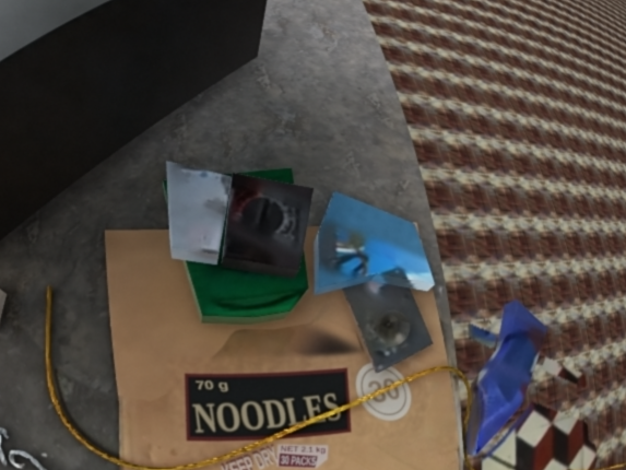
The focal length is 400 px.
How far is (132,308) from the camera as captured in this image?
1.370 ft

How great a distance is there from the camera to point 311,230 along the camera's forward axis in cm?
52.1

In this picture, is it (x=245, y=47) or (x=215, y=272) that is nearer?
(x=215, y=272)

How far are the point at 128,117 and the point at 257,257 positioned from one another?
22.5 centimetres

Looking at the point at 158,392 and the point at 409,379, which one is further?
the point at 409,379

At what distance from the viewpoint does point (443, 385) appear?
479 millimetres

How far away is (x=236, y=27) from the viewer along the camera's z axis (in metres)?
0.477

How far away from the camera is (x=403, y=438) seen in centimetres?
43.9

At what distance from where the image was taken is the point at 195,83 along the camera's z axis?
1.614 feet

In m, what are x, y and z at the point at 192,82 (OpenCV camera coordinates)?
(-0.153, -0.200, 0.486)

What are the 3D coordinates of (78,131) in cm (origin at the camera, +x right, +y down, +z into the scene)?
(-24.5, -10.8, 36.4)

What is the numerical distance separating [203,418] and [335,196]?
1.036ft

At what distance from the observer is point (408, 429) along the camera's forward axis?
44.5cm

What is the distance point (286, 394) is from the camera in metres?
0.427

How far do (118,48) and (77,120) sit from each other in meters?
0.088

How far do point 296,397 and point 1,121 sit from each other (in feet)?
1.345

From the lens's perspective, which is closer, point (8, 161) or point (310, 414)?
point (8, 161)
